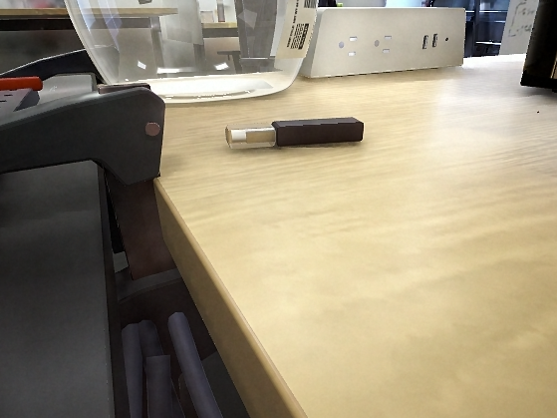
[request] Tell me how wide the black usb stick at (x=338, y=130) is.
[reply] 1.2 centimeters
[request] What is the direct line distance between the white box at (x=418, y=28) and the black usb stick at (x=338, y=130)?
Options: 27.8 centimeters | 59.0 centimeters
[reply] 27.8 centimeters
[request] Which is farther from the spot the photo was taken from, the white box at (x=418, y=28) or the black usb stick at (x=338, y=130)?
Options: the black usb stick | the white box
[reply] the white box
[request] Okay, and how long is the black usb stick at (x=338, y=130)?
Options: 9.7 centimeters | 4.1 centimeters | 2.6 centimeters | 6.3 centimeters
[reply] 4.1 centimeters
